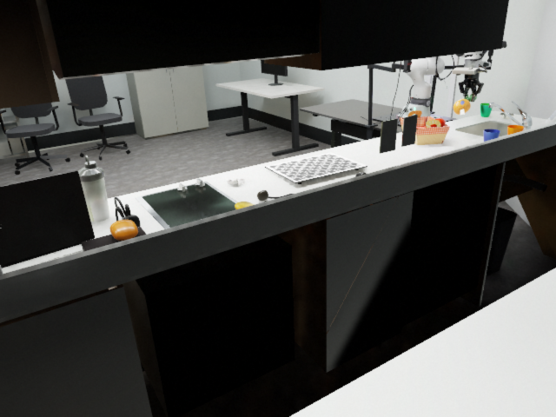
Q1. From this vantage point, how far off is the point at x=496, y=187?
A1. approximately 2.18 m

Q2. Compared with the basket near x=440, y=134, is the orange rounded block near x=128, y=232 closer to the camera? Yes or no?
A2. yes

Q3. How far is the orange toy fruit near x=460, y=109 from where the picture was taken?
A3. approximately 2.40 m

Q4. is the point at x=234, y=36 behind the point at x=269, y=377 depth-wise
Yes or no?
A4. no

